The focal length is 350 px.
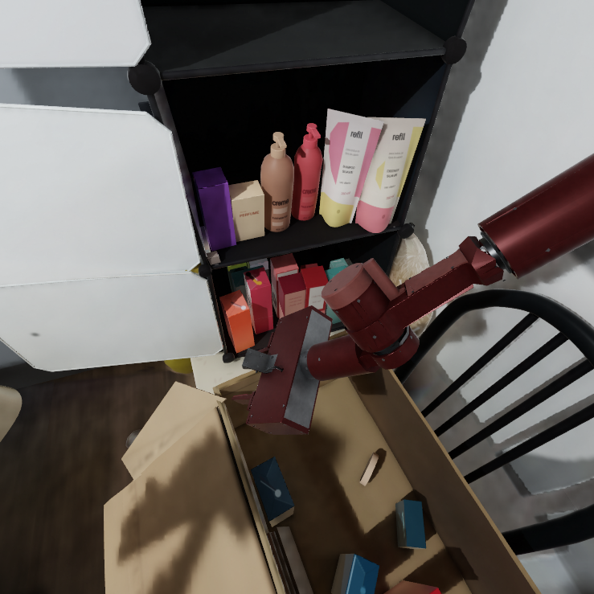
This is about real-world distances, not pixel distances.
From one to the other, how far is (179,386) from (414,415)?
16.43 inches

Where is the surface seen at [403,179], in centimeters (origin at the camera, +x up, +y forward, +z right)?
(23.0, 64.0, 20.6)

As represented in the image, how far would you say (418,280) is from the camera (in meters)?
0.33

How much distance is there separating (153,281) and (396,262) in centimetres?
53.2

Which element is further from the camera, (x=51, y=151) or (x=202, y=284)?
(x=202, y=284)

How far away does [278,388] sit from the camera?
1.518 feet

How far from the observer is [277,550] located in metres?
0.56

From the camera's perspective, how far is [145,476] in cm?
71.2

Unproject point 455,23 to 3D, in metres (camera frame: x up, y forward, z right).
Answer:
(0.401, 0.457, 0.232)

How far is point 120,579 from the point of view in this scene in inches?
26.54

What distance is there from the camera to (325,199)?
2.289 feet

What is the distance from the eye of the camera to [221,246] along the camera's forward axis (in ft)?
2.21

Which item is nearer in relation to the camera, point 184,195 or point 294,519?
point 184,195

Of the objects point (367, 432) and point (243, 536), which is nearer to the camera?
point (243, 536)

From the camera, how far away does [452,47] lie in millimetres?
461

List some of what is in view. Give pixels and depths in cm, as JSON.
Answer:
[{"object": "dark blue package", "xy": [274, 492], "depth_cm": 63.3}, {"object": "beige box", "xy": [247, 222], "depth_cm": 65.3}]

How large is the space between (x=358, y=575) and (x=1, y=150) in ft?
2.43

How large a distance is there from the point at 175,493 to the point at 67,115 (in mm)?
606
